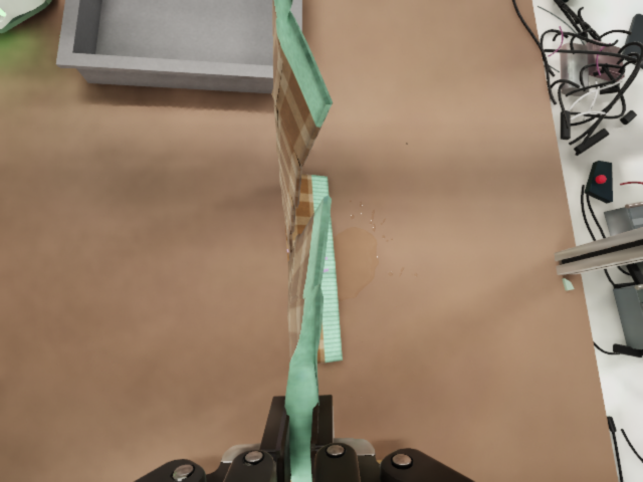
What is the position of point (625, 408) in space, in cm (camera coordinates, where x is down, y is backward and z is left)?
(29.0, -66.2, -52.6)

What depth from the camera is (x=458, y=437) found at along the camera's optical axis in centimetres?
61.7

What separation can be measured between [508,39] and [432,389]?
695 millimetres

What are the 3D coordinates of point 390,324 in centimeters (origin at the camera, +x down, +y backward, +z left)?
(14.0, -64.0, -11.5)

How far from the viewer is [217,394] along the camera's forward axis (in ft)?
1.942

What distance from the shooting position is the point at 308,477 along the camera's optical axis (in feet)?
0.441

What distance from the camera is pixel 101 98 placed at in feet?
2.172

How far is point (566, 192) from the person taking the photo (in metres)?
0.721

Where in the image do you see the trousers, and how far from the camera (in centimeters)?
[323, 333], 61.0 centimeters

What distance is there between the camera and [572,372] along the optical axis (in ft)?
2.154

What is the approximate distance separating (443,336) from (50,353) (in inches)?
24.37

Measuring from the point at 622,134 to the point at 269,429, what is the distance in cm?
93.5

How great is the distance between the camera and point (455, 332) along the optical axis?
2.127 feet

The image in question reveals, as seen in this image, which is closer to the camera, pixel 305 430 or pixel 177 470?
pixel 177 470

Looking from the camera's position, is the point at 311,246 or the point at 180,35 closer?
the point at 311,246

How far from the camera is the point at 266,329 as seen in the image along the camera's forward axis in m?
0.618

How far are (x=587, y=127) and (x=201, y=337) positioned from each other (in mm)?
829
